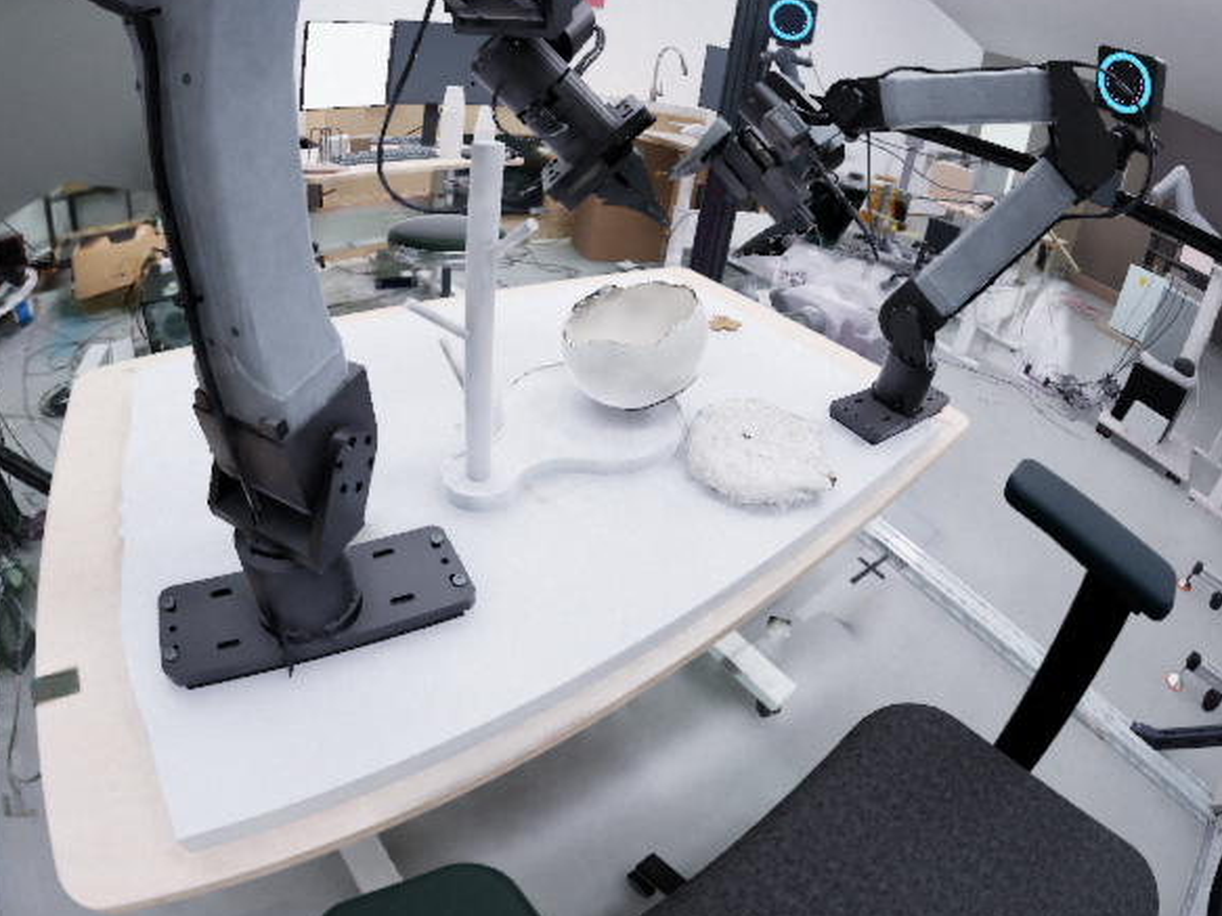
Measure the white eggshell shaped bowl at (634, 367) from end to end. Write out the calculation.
Physical size ≈ 12.7 cm
Edge pixels: (560, 345), (707, 345)
Apparent size = 707 - 560 = 147 px
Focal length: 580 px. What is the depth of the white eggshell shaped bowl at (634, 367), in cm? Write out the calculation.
Distance from the camera = focal length * physical size / apparent size = 580 * 12.7 / 147 = 50.1 cm
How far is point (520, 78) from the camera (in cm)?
37.4
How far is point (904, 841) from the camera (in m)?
0.35
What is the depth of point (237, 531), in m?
0.25
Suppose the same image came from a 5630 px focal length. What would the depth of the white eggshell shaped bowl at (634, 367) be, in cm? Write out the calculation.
Distance from the camera = focal length * physical size / apparent size = 5630 * 12.7 / 147 = 486.4 cm
